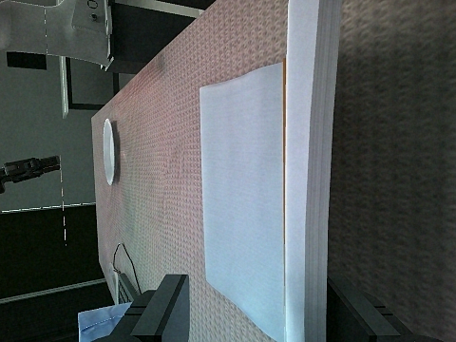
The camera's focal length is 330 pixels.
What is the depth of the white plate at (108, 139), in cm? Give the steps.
Physical span ≈ 16.3 cm
Edges: (110, 122), (110, 185)
Span in the image = 185 - 122 = 63 px
Distance from the camera = focal length × physical span / span in the image = 330 × 16.3 / 63 = 85.4 cm
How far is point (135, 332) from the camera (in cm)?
6.7
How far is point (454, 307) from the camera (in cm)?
14.0
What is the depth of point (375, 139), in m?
0.169
